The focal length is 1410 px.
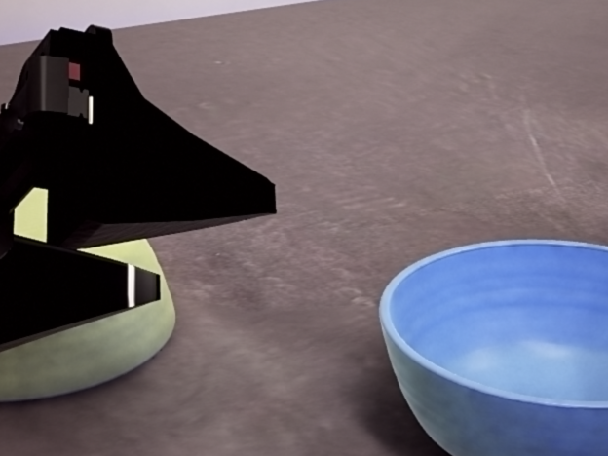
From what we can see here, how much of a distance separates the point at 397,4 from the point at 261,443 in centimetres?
68.5

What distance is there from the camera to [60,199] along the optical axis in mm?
415

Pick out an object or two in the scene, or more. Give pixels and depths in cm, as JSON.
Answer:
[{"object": "blue bowl", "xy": [532, 321], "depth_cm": 58.0}]

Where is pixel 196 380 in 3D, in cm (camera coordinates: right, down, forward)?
(-4.4, 6.3, 58.5)

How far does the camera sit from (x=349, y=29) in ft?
3.58

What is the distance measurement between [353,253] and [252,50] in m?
0.37

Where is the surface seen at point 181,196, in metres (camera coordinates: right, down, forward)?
(-0.038, -0.010, 0.441)

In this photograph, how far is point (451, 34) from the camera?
3.548 ft

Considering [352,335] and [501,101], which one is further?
[501,101]

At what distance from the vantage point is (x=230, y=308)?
0.65 meters

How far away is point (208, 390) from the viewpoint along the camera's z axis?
0.58 meters

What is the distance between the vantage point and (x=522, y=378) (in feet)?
1.87

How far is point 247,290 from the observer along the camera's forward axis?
26.12 inches

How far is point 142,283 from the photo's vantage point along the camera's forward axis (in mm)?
533

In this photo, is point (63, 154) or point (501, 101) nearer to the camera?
point (63, 154)

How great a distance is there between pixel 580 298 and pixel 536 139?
0.976ft

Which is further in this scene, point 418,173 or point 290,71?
point 290,71

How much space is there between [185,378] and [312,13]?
23.56 inches
